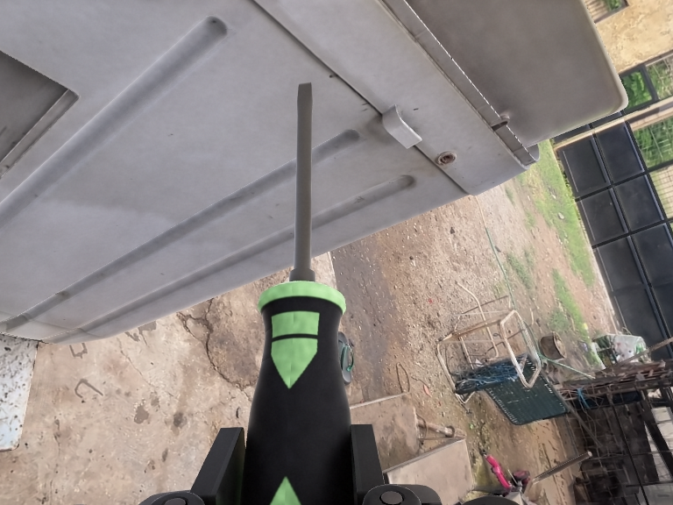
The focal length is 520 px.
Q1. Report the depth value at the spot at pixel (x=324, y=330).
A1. 0.161 m

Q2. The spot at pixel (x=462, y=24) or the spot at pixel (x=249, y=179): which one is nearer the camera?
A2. the spot at pixel (x=462, y=24)

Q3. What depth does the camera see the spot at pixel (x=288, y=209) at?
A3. 0.417 m

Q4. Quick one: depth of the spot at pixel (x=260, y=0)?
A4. 0.247 m

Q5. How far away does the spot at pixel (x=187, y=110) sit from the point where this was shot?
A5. 0.312 m

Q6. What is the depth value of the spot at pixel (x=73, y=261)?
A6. 0.486 m

